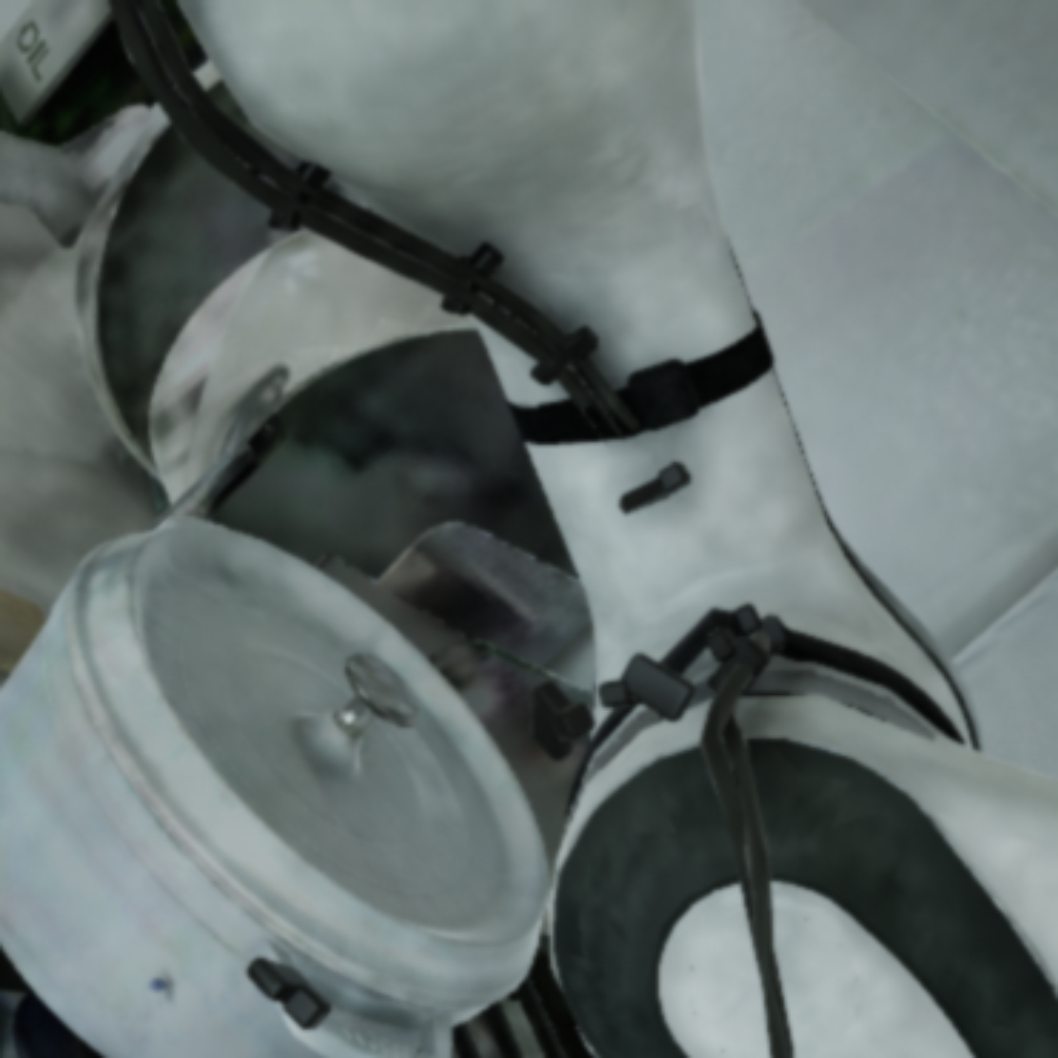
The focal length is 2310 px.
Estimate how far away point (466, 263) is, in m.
0.518
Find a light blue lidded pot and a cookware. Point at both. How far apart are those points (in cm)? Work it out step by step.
Light blue lidded pot: pixel (58, 802), depth ≈ 85.6 cm
Cookware: pixel (298, 754), depth ≈ 90.9 cm
Gap across the image ≈ 9.0 cm
Depth gap = 90.9 - 85.6 = 5.3 cm
Total distance = √(gap across the image² + depth gap²) = √(9.0² + 5.3²) = 10.4 cm
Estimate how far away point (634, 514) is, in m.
0.566
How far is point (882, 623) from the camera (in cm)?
56.3
